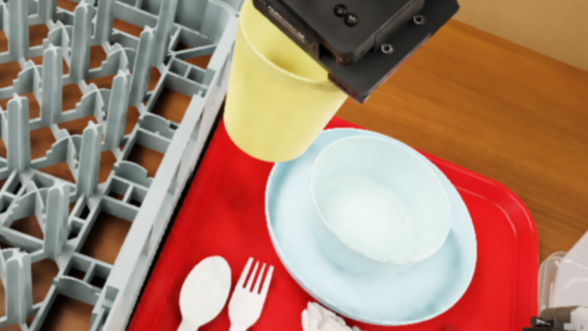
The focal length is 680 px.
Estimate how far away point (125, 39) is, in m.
0.621
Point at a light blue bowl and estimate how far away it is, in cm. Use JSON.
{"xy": [368, 185], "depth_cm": 60.1}
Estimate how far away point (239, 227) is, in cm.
54.6
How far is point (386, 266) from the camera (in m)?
0.511
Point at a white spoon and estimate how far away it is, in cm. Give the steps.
Pixel: (217, 279)
Endpoints: (180, 300), (219, 311)
Span in pixels = √((219 − 180)² + (311 − 300)²) = 41 px
Real span ≈ 2.9 cm
Distance = focal length × real span / span in pixels = 680 × 2.9 / 41 = 48.1 cm
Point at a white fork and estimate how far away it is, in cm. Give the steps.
Pixel: (249, 313)
Endpoints: (229, 302), (261, 313)
Span in pixels = √((261 − 229)² + (313 − 302)²) = 34 px
Real span ≈ 2.5 cm
Distance = focal length × real span / span in pixels = 680 × 2.5 / 34 = 50.0 cm
